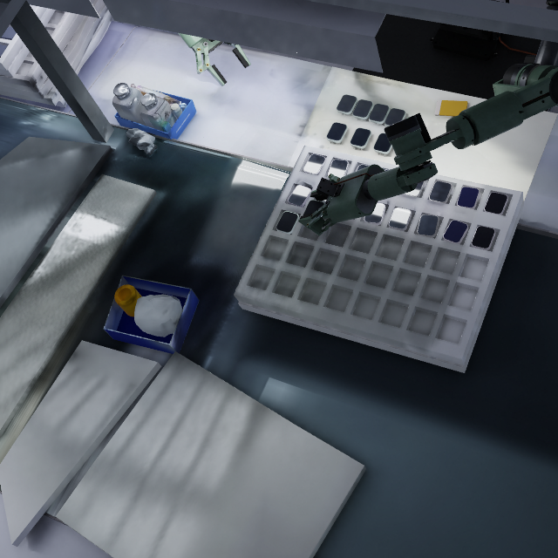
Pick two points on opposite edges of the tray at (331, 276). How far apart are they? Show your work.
Actual size ≈ 46.8 cm
Edges: (271, 214), (494, 279)
Size in the image = √((494 − 271)² + (279 − 214)²) = 232 px
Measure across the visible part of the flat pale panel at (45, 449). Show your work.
Actual size ≈ 36.6 cm
Edges: (3, 502), (122, 352)
Size in the image = √((122 − 3)² + (502 − 352)²) = 191 px
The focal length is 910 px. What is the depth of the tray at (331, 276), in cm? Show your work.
Depth = focal length × actual size ÷ size in the image = 910 × 46.8 ÷ 232 = 183.6 cm
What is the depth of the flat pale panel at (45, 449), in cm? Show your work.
Depth = focal length × actual size ÷ size in the image = 910 × 36.6 ÷ 191 = 174.4 cm
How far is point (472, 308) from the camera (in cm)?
165.0
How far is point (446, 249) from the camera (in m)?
1.724
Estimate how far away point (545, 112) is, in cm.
190.5
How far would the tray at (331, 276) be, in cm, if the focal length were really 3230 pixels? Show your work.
Depth = focal length × actual size ÷ size in the image = 3230 × 46.8 ÷ 232 = 651.6 cm
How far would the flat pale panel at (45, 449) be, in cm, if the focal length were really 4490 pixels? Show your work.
Depth = focal length × actual size ÷ size in the image = 4490 × 36.6 ÷ 191 = 860.4 cm
